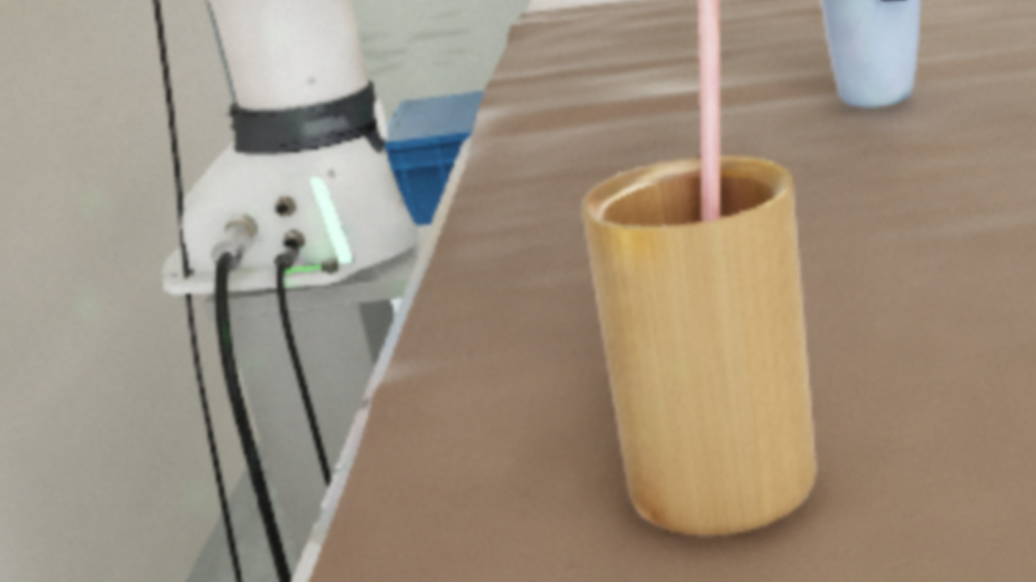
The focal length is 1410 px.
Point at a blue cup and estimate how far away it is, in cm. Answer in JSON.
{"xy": [849, 15], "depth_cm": 104.4}
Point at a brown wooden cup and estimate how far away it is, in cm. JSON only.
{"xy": [735, 281], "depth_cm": 50.7}
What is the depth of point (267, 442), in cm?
129.6
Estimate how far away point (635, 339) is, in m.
0.522
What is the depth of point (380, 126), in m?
1.211
